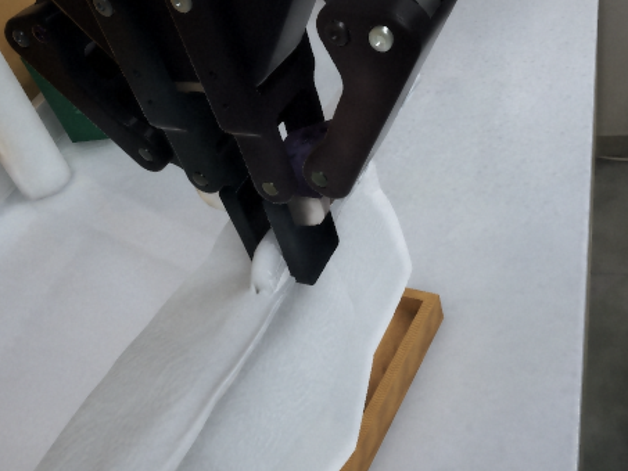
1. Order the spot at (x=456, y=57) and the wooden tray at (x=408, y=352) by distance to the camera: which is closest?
The wooden tray at (x=408, y=352)
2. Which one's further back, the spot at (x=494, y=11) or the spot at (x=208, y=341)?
The spot at (x=494, y=11)
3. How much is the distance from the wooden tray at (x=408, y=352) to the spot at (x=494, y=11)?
505 millimetres
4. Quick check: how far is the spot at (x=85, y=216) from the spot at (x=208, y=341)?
530 millimetres
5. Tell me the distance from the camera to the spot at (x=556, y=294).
470 millimetres
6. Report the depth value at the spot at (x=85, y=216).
699 millimetres
